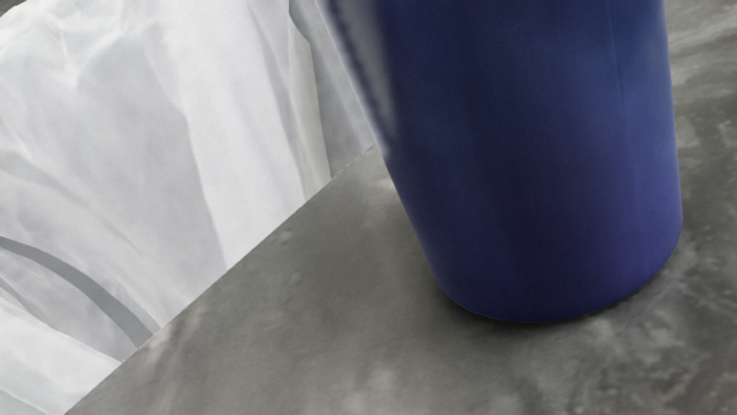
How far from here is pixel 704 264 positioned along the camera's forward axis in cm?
42.7

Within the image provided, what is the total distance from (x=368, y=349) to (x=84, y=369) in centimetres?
29.3

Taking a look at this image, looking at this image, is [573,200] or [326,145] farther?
[326,145]

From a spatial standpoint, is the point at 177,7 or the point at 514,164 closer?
the point at 514,164

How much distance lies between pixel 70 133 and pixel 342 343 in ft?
1.71

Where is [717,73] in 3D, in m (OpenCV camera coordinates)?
(0.091, -0.035, 0.483)

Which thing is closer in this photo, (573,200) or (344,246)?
(573,200)

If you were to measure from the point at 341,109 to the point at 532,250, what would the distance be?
68.2 centimetres

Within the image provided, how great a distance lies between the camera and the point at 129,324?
1.02 metres

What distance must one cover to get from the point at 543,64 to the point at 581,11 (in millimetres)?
13

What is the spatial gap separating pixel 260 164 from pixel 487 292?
2.010ft

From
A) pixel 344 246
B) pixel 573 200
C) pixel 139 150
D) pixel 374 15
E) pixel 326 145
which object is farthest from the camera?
pixel 326 145

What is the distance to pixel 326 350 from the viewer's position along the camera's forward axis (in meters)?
0.44

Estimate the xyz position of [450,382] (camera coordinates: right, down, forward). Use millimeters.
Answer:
(19, 40, 417)

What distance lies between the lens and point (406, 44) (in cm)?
37.3

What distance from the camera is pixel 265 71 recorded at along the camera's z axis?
1.02m

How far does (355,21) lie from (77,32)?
0.58 metres

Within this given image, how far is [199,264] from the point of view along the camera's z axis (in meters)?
1.00

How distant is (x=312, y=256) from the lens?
0.47m

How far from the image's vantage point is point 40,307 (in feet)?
2.92

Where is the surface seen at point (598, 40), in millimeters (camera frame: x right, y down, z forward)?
(47, -34, 376)

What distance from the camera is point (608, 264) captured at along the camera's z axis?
41.4cm

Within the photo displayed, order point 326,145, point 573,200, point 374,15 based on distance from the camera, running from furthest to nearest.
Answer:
point 326,145 → point 573,200 → point 374,15
